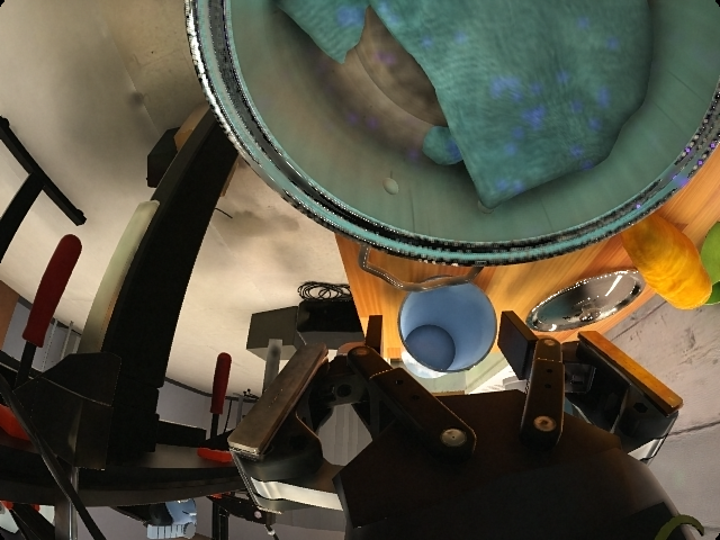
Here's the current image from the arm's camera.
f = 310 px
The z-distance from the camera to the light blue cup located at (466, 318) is 16.9 cm.
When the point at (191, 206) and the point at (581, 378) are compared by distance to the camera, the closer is the point at (581, 378).
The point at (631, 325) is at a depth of 20.1 cm.
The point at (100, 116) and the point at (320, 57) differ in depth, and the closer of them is the point at (320, 57).
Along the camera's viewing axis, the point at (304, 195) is 5.7 cm out.
